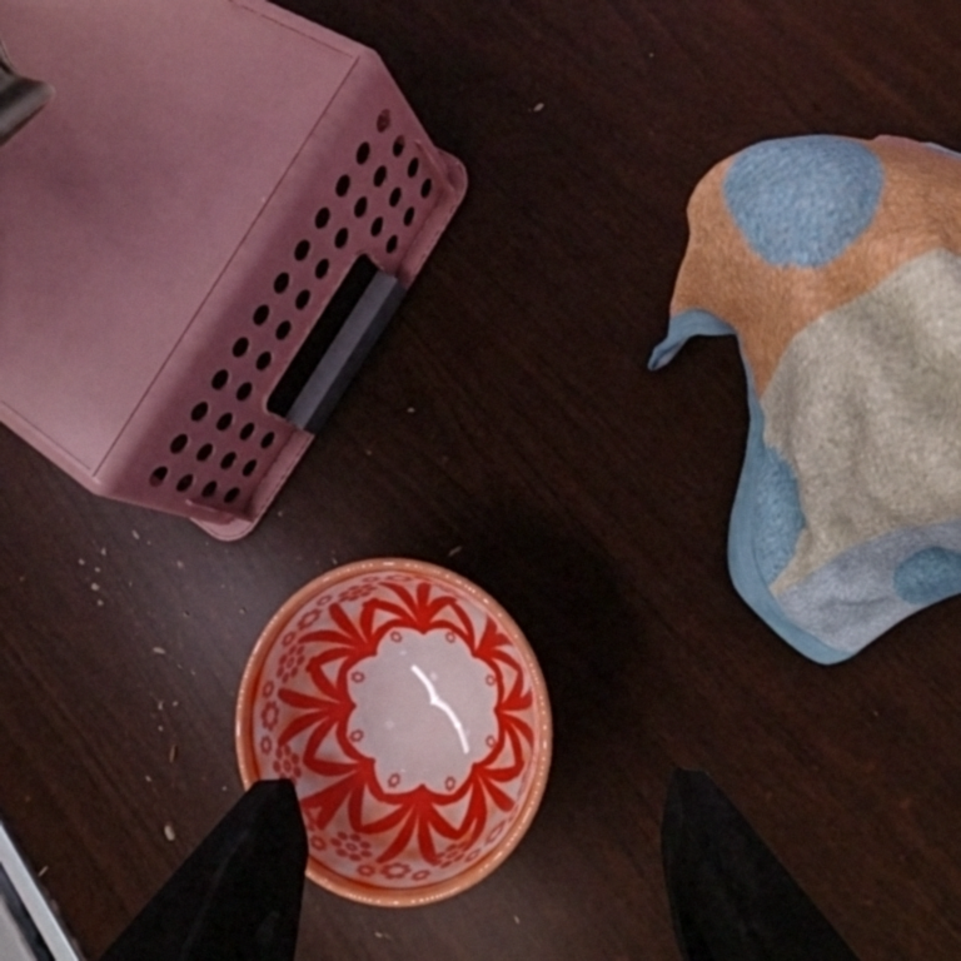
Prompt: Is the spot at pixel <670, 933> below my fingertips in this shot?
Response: Yes.

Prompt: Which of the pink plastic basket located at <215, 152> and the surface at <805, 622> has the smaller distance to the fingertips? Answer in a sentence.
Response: Relative to the fingertips, the closer of the pink plastic basket located at <215, 152> and the surface at <805, 622> is the surface at <805, 622>.

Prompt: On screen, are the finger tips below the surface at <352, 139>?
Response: Yes.

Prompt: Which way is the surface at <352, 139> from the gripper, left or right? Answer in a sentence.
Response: For alignment with the surface at <352, 139>, the direction of travel is left.

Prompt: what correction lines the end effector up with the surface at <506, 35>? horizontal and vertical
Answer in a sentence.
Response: Pointing the fingers straight at the surface at <506, 35> calls for a shift of 0.9 cm to the right and 9.2 cm up.

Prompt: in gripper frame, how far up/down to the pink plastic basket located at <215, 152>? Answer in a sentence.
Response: The up/down offset of the pink plastic basket located at <215, 152> from the tool axis, in the end effector's frame, is 5.3 cm up.

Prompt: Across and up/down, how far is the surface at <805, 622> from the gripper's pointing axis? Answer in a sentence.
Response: In the gripper's frame, pointing the fingers straight at the surface at <805, 622> calls for a shift of 10.9 cm to the right and 8.1 cm down.

